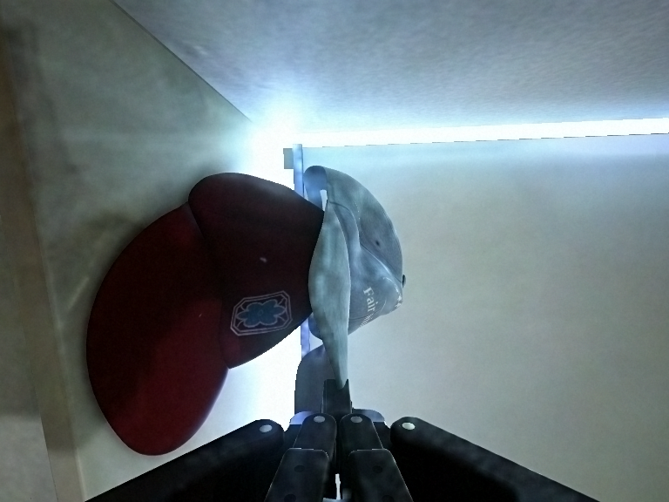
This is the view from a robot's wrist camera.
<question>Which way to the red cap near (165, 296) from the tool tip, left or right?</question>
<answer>I'm going with left.</answer>
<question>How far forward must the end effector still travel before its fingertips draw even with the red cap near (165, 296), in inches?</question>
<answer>1.9 in or so.</answer>
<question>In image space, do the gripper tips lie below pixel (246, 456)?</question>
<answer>No.</answer>
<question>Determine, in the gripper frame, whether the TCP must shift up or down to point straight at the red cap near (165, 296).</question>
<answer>You'd move up.</answer>
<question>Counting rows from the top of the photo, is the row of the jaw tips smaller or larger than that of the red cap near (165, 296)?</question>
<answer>The row number is larger for the jaw tips.</answer>
